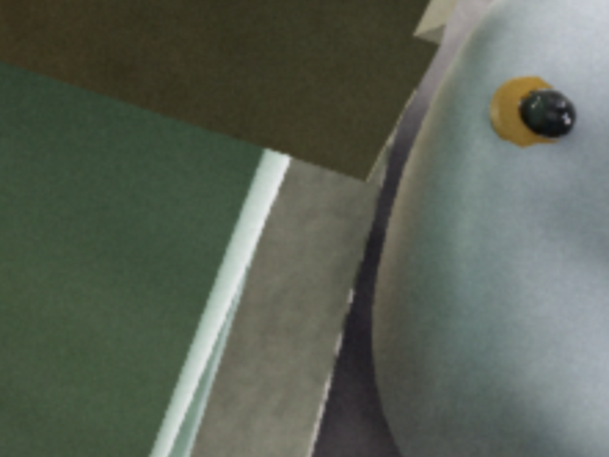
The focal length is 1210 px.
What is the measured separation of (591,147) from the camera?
91.4 cm

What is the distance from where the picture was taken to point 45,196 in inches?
15.09

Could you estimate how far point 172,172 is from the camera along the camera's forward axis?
0.353m

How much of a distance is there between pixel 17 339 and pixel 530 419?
43.8cm

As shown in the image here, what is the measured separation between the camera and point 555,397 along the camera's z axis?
32.56 inches

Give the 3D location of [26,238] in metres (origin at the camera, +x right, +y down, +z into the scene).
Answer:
(-0.096, 0.004, 0.410)

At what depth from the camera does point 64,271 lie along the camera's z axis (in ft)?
1.390

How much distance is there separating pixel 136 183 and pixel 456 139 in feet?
1.952

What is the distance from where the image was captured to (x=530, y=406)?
830 mm

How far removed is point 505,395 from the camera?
0.837m

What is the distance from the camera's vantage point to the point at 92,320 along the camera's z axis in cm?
45.2

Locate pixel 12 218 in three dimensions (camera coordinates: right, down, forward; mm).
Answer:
(-98, -3, 401)

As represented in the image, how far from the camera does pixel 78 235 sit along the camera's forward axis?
0.399m

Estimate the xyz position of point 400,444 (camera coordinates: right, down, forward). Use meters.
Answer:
(0.072, 0.167, 0.976)
